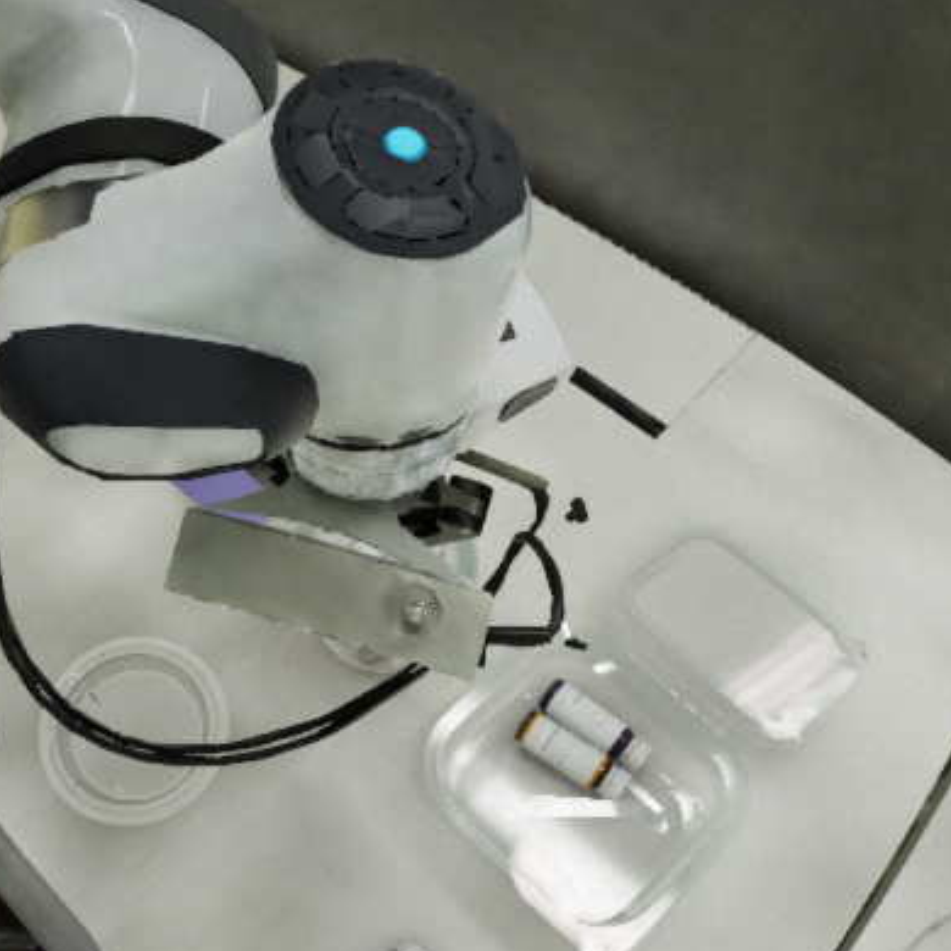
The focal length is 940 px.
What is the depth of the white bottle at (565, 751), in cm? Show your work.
Actual span ≈ 6.3 cm
Endpoints: (522, 722), (604, 777)
Span in pixels = √((604 - 522)² + (777 - 722)²) = 99 px
Distance from the camera = focal length · actual span / span in pixels = 940 · 6.3 / 99 = 59.8 cm
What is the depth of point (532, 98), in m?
0.866
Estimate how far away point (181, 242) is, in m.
0.234
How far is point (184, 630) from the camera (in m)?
0.632
